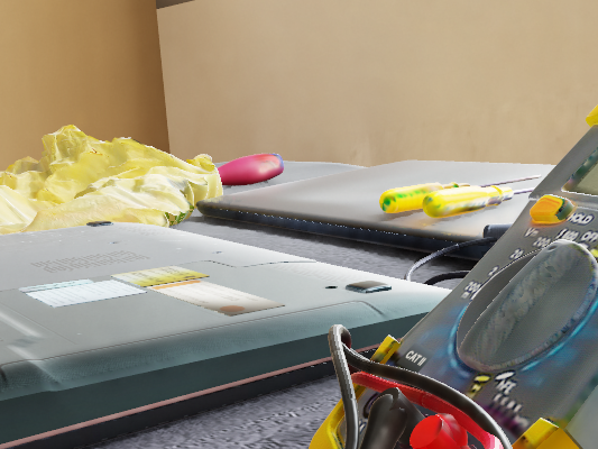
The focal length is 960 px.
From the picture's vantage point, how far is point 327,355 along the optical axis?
1.111ft

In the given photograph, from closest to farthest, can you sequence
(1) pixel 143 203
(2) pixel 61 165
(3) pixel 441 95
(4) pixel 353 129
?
(1) pixel 143 203 → (2) pixel 61 165 → (3) pixel 441 95 → (4) pixel 353 129

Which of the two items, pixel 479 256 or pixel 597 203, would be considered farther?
pixel 479 256

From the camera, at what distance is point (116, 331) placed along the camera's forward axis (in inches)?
12.97

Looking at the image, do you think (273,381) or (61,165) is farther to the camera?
(61,165)

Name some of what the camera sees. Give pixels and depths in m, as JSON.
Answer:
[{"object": "yellow screwdriver", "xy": [469, 198], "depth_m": 0.580}, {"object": "red screwdriver", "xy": [250, 175], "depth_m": 0.979}]

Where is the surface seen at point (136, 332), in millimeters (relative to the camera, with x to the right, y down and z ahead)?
(-55, 36, 326)

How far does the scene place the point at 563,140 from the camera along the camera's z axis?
4.396 ft

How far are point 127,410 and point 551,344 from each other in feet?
0.488

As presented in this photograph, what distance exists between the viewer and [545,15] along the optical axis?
133.1 cm

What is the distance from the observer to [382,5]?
162.9 cm

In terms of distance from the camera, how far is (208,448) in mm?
286

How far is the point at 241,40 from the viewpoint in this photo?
6.701 feet

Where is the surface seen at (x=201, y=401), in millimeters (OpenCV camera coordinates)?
(-32, 57, 314)

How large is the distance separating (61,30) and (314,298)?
2019mm

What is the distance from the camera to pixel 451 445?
0.613 feet

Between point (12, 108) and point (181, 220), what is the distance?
1.578 meters

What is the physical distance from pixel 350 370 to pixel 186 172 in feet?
1.961
